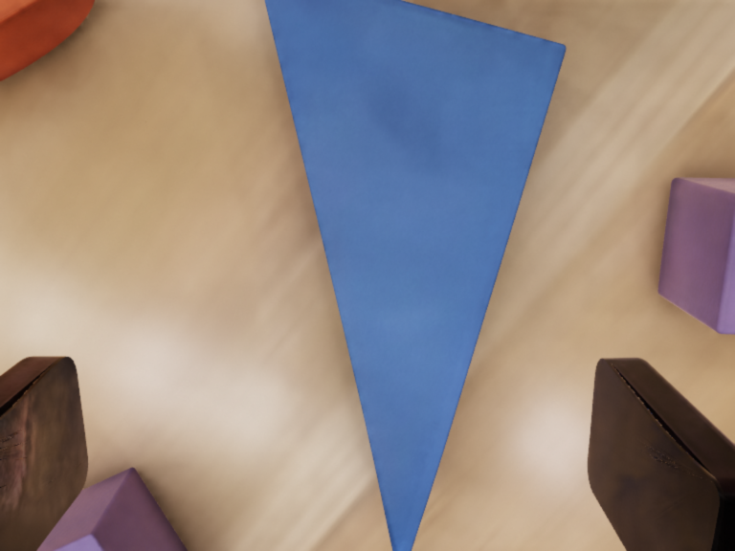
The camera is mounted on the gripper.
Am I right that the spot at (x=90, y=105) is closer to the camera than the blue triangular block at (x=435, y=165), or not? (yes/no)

no

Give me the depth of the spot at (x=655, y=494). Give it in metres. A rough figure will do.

The spot at (x=655, y=494) sits about 0.08 metres away.

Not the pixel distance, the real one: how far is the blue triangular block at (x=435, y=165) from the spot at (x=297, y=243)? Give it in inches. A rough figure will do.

2 inches or so.

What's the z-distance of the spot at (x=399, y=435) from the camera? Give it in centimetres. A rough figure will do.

That's 18 centimetres.

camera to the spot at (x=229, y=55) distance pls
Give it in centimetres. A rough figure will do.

Its depth is about 20 centimetres.

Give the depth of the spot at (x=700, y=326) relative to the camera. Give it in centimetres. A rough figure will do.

22 centimetres, roughly.

